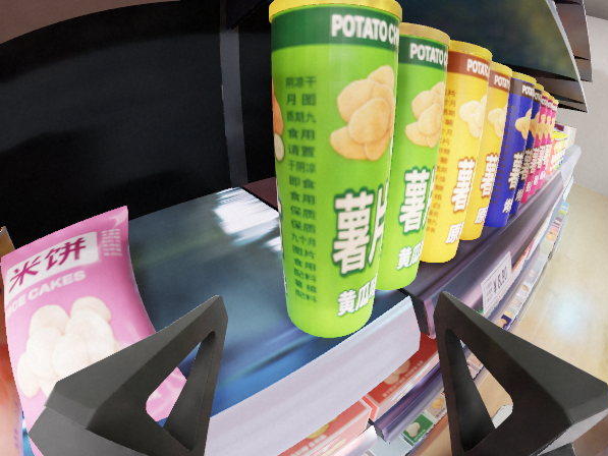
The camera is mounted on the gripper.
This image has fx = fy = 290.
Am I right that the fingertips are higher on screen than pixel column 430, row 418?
Yes.

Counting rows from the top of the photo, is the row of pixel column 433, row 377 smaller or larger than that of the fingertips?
Larger.

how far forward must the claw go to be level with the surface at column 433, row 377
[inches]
Approximately 7.2 inches.

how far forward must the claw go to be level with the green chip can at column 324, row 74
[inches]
Approximately 2.0 inches.

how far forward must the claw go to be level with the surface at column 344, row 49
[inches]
Approximately 2.0 inches.

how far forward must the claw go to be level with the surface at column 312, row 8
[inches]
Approximately 2.1 inches.

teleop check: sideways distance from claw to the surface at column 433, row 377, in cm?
Right 18.7 centimetres.

